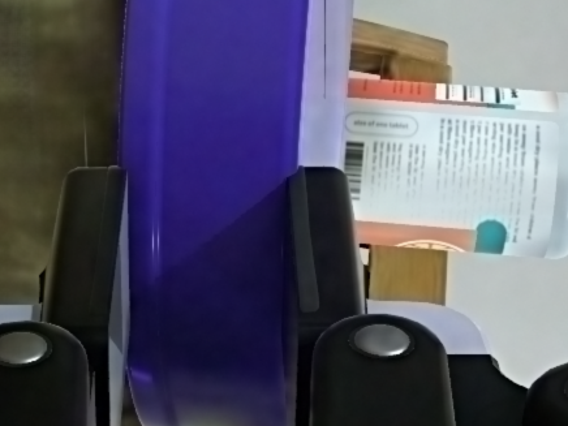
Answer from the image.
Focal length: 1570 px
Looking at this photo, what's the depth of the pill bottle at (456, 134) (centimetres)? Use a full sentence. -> The z-distance from the camera to the pill bottle at (456, 134) is 45.8 cm.
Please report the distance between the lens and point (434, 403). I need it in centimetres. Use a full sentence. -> In camera coordinates, point (434, 403) has a depth of 13.4 cm.
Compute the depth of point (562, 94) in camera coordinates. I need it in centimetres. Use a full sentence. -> From the lens, point (562, 94) is about 47.3 cm away.
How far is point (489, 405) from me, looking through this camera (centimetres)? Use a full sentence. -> The image puts point (489, 405) at a depth of 14.5 cm.
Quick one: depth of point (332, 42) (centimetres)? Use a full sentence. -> Along the camera's viewing axis, point (332, 42) is 22.7 cm out.
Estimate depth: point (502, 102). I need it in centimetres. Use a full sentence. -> In camera coordinates, point (502, 102) has a depth of 46.5 cm.
